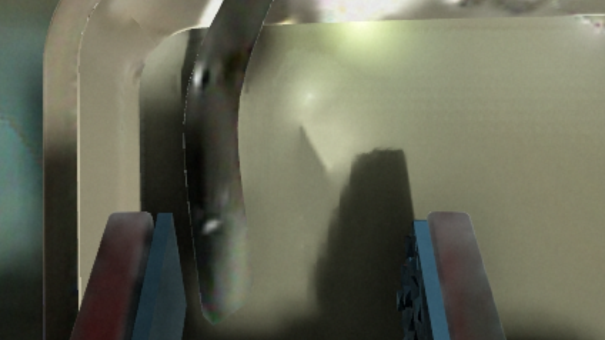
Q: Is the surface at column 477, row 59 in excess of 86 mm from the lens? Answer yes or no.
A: yes
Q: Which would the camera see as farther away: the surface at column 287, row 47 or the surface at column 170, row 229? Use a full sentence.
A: Of the surface at column 287, row 47 and the surface at column 170, row 229, the more distant from the viewpoint is the surface at column 287, row 47.
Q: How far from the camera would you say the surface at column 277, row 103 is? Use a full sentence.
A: The depth of the surface at column 277, row 103 is 131 mm.
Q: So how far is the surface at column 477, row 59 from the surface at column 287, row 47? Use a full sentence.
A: Between the surface at column 477, row 59 and the surface at column 287, row 47, the distance is 34 mm.
